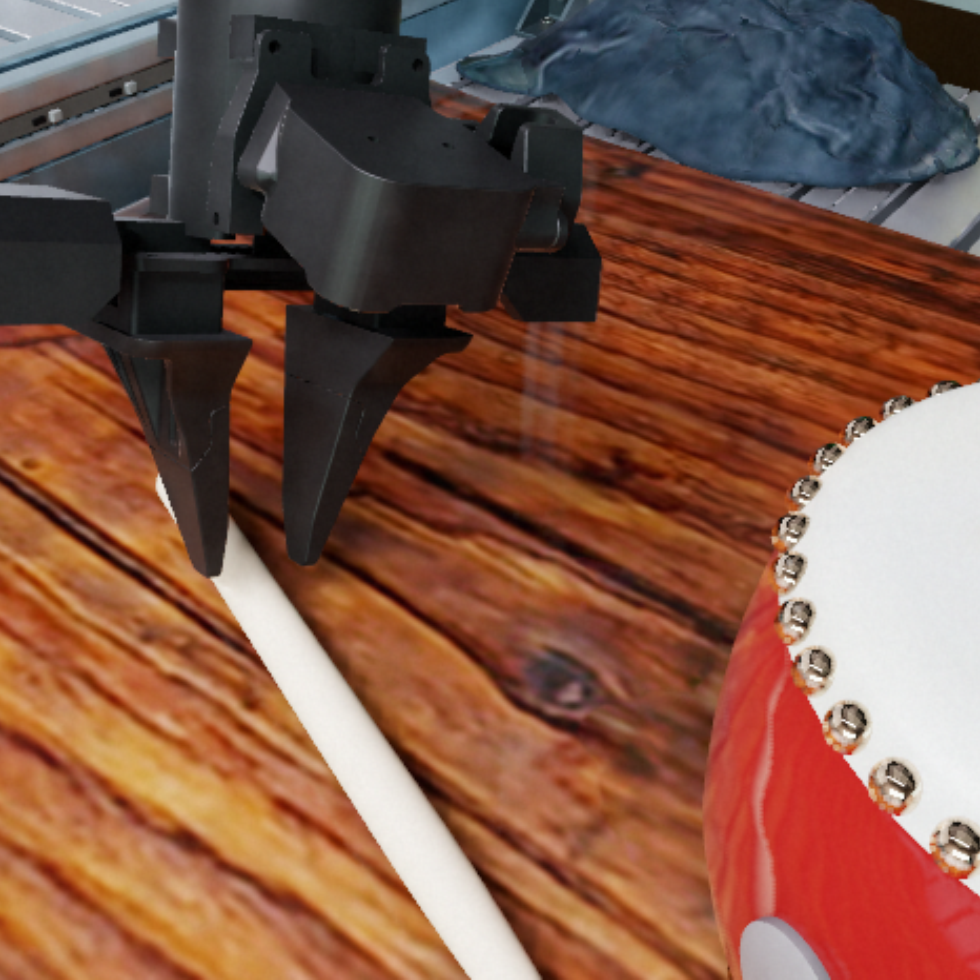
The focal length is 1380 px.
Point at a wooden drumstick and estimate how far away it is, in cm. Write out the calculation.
Pixel: (341, 726)
Edges: (338, 779), (390, 744)
Size in the image = √((390 - 338)² + (779 - 744)²) = 63 px
True size ≈ 1.5 cm
Distance from the camera = focal length · true size / size in the image = 1380 · 1.5 / 63 = 32.9 cm
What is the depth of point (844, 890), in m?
0.22
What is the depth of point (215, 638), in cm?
38.7
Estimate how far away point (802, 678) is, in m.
0.23
